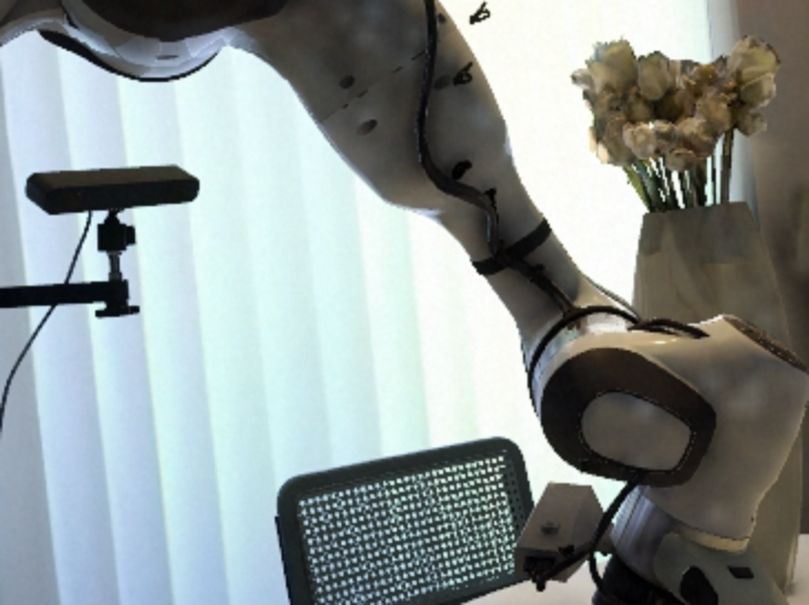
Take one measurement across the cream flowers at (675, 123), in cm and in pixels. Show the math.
Real span ≈ 19.6 cm
Edges: (592, 122), (766, 125)
Span in the image = √((766 − 592)² + (125 − 122)²) = 174 px
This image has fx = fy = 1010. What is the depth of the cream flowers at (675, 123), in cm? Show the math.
Distance = focal length × real span ÷ span in the image = 1010 × 19.6 ÷ 174 = 113.8 cm
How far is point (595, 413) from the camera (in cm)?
63.7
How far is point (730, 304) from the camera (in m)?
1.127
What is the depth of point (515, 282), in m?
0.743
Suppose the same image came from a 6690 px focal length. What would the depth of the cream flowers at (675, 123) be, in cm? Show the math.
Distance = focal length × real span ÷ span in the image = 6690 × 19.6 ÷ 174 = 753.6 cm
